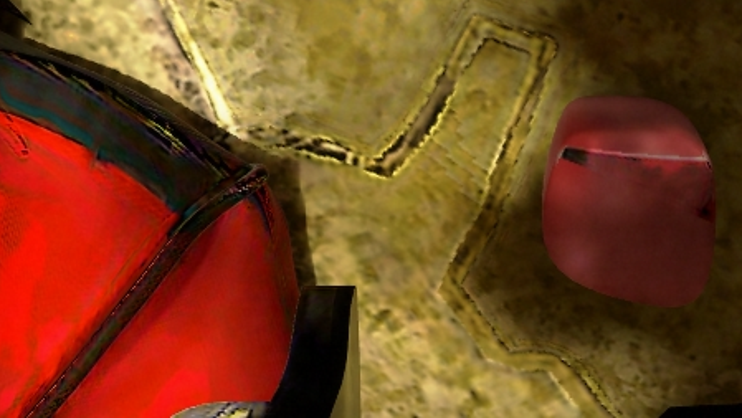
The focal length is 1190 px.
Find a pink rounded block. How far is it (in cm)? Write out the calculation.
Location: (653, 235)
Opposite edges: (628, 96), (628, 300)
Size in pixels = 300 - 96 = 204 px
Real size: about 5.5 cm
Depth = focal length * real size / size in pixels = 1190 * 5.5 / 204 = 32.1 cm
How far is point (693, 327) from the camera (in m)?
0.363
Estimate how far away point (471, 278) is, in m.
0.366
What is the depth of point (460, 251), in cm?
36.4
